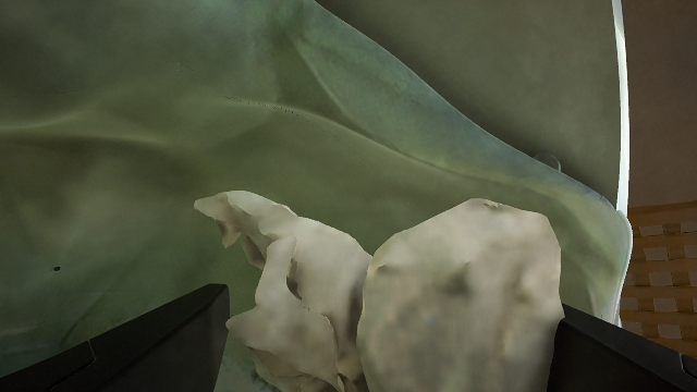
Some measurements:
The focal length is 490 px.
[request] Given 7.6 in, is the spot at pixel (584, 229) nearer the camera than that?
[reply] Yes.
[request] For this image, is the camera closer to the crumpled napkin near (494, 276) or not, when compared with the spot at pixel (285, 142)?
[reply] Yes.
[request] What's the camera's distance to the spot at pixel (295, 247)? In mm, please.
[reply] 85 mm.
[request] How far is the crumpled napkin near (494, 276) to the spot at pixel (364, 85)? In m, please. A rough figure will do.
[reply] 0.08 m.
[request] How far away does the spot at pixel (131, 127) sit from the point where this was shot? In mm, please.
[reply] 193 mm.
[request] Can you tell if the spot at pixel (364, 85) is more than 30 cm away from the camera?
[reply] No.
